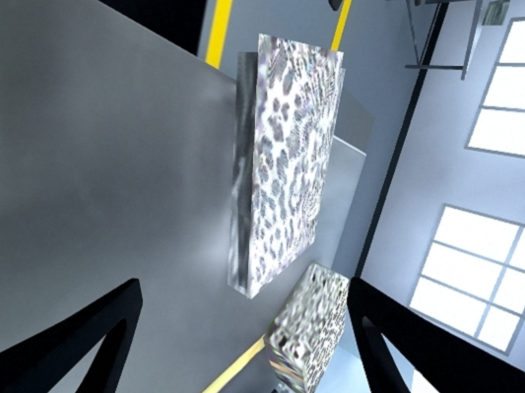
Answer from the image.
Please state the horizontal and vertical adjustment that aligns the gripper's axis with point column 284, row 163. (in m) Answer: Right: 0.029 m, up: 0.017 m.
Please state the horizontal and vertical adjustment that aligns the gripper's axis with point column 317, row 64. (in m) Answer: Right: 0.055 m, up: 0.089 m.
Along the gripper's pointing direction, how far is the fingertip plane from point column 284, row 163? (in m) Answer: 0.114 m.
